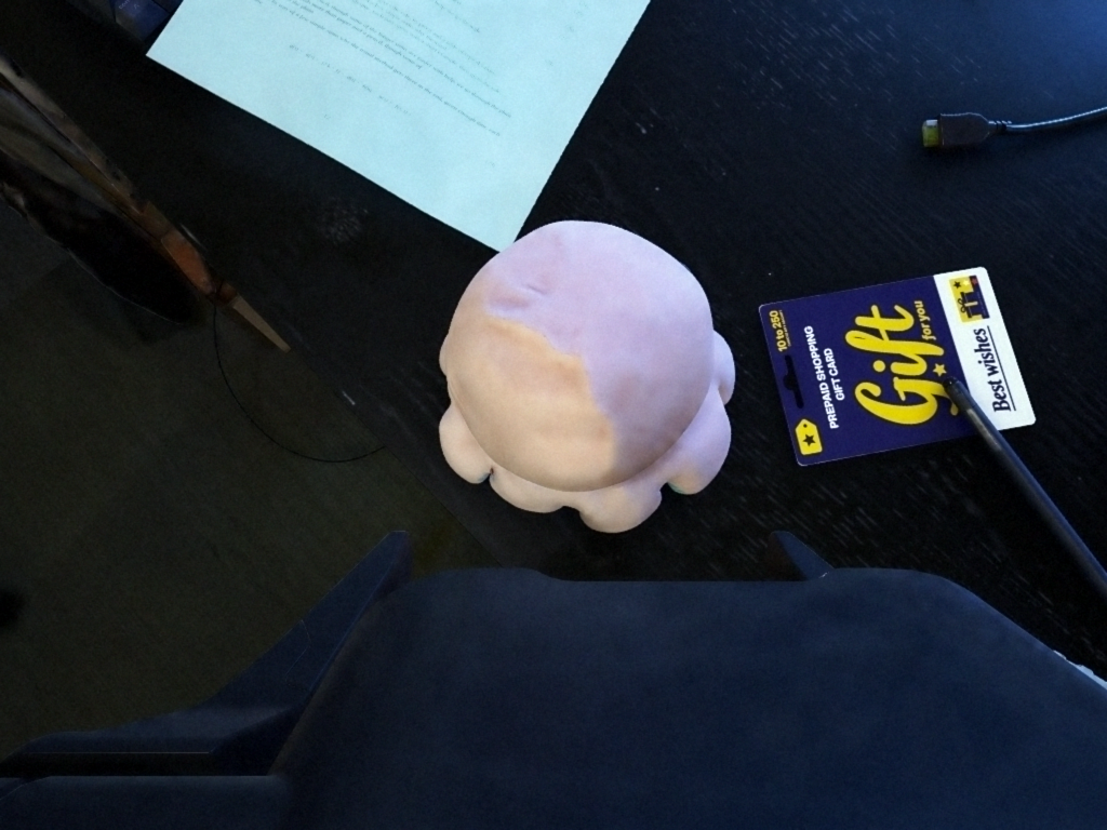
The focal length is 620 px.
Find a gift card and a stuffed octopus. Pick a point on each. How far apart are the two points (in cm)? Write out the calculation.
Gift card: at (869, 375), depth ≈ 34.1 cm
Stuffed octopus: at (636, 360), depth ≈ 21.8 cm
Difference in the image plane ≈ 14.5 cm
Depth difference = 34.1 - 21.8 = 12.3 cm
Straight-line distance = sqrt(difference in the image plane^2 + depth difference^2) = sqrt(14.5^2 + 12.3^2) = 19.0 cm
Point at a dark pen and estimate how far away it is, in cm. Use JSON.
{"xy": [1013, 468], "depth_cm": 32.4}
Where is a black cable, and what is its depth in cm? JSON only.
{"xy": [976, 128], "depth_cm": 36.0}
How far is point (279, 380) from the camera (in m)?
1.088
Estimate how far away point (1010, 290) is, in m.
0.354
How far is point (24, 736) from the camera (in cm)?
97.7
